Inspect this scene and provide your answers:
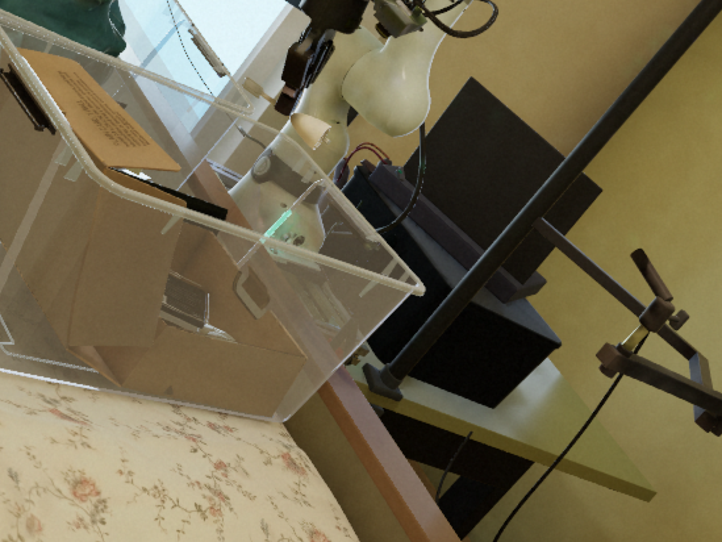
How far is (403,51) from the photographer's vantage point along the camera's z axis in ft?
6.36

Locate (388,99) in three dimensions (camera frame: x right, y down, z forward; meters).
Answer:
(0.044, -0.273, 1.935)

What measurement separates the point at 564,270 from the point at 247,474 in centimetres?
206.5

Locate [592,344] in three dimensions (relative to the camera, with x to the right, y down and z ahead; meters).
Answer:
(0.614, 0.193, 3.241)

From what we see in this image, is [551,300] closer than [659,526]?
No

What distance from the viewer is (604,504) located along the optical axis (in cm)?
309.1

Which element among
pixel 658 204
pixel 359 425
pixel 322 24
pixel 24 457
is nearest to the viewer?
pixel 24 457

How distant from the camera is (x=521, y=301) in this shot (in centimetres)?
236.9

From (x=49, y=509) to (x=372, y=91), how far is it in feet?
3.30

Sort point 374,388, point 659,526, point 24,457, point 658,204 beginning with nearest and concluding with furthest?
1. point 24,457
2. point 374,388
3. point 659,526
4. point 658,204

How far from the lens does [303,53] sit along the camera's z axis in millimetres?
1437

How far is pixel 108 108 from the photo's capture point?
137.7 cm

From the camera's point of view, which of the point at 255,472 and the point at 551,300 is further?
the point at 551,300

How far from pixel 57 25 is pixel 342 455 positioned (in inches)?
27.03

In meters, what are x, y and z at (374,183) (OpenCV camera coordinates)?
(0.025, -0.166, 2.313)

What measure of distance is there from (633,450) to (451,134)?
117.7 cm

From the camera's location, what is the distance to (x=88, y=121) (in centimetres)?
132.1

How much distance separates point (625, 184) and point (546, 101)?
1.037 feet

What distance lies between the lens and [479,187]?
2.28m

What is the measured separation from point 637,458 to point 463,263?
3.497ft

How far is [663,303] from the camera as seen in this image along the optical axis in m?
1.35

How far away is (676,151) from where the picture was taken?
323.3 cm
